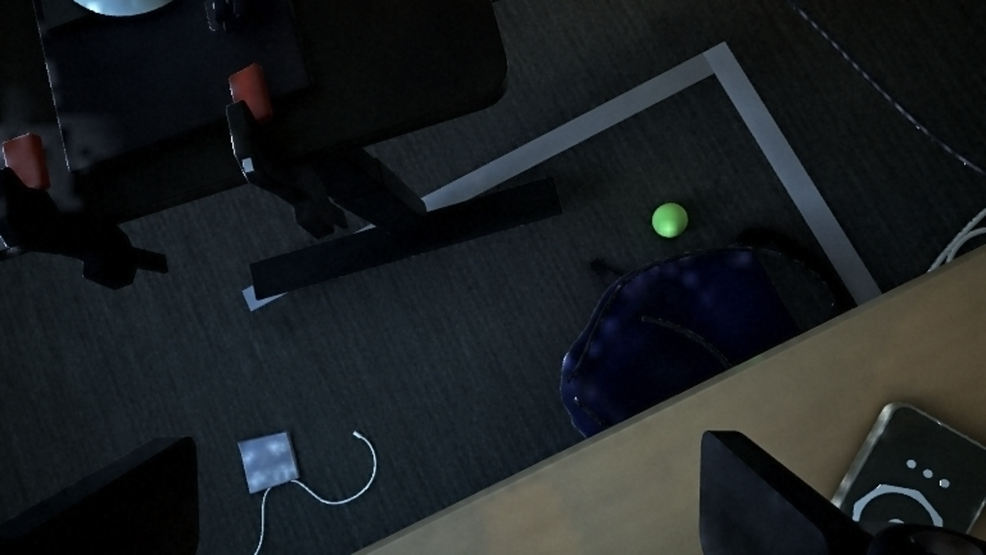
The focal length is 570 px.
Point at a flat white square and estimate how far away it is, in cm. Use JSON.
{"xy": [266, 460], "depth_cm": 116.4}
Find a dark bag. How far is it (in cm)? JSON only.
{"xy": [652, 321], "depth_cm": 93.5}
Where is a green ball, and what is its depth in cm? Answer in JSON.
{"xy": [670, 224], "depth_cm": 106.9}
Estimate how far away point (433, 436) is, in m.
1.14
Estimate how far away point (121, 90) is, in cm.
42.9
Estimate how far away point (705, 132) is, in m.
1.14
